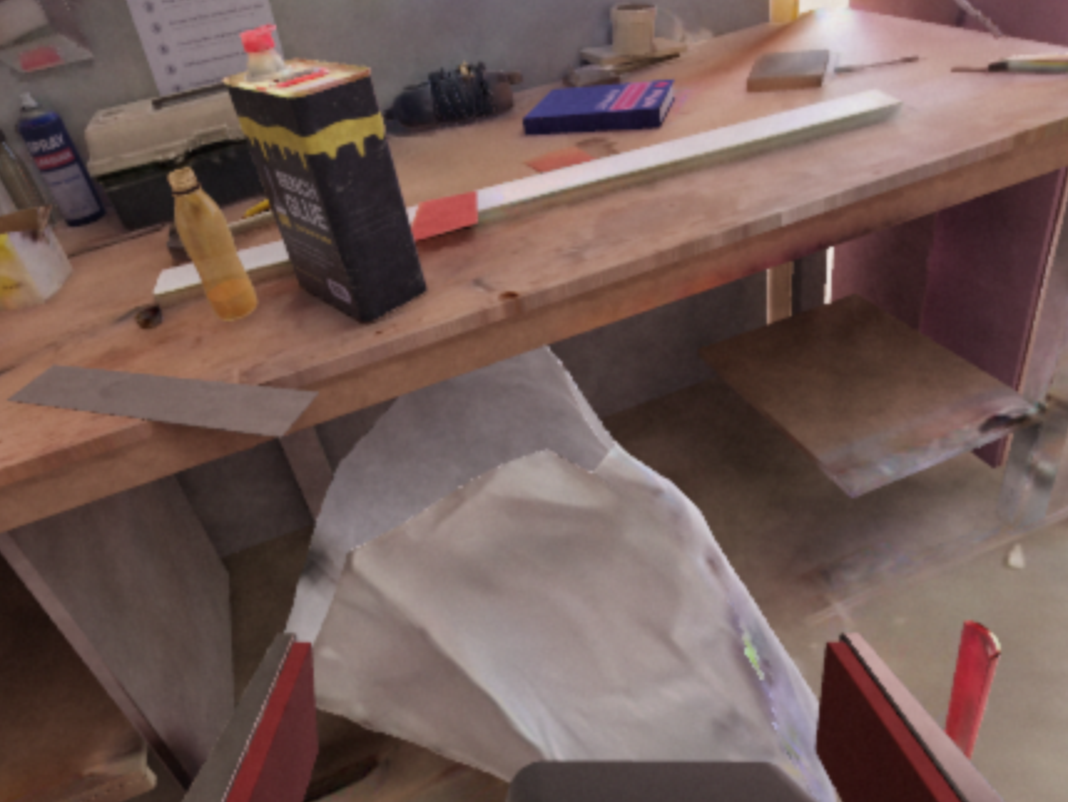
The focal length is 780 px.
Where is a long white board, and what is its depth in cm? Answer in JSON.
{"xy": [768, 135], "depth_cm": 101.1}
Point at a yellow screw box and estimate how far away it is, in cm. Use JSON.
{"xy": [26, 277], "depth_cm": 101.8}
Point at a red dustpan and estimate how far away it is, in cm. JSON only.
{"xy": [974, 641], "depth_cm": 61.4}
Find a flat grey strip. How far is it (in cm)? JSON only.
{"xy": [210, 409], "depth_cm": 75.0}
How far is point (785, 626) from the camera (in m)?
1.366
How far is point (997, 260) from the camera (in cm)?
139.9
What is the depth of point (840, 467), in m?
1.271
